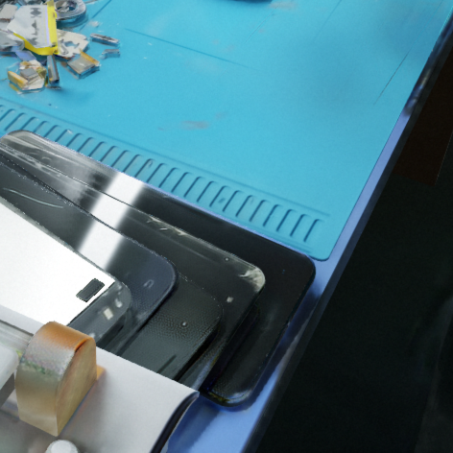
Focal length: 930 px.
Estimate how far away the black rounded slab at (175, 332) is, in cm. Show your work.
True span ≈ 2.2 cm
Opposite edges: (151, 314), (197, 349)
Apparent span = √((197 - 151)² + (349 - 314)²) = 58 px
Depth = focal length × true span / apparent span = 930 × 2.2 / 58 = 35.3 cm
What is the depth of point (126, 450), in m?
0.22
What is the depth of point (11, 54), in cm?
48.7
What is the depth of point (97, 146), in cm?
43.8
